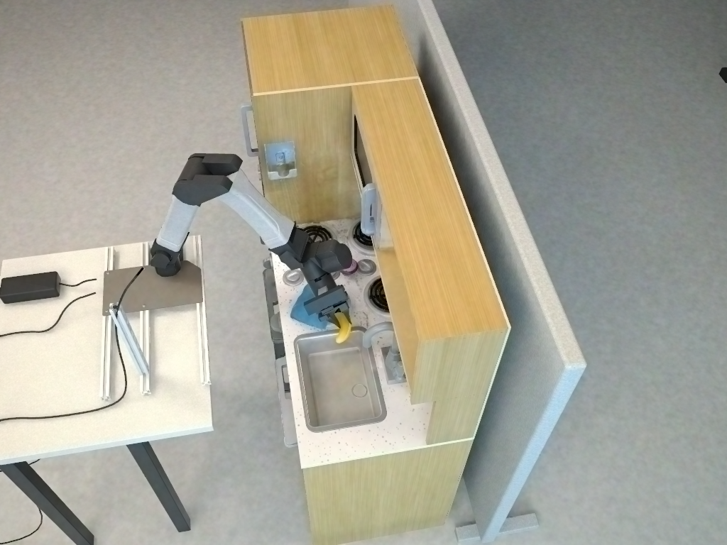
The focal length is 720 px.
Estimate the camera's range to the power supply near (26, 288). 1.69 m
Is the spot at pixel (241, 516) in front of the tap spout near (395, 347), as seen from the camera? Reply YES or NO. NO
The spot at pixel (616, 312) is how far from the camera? 2.54 m
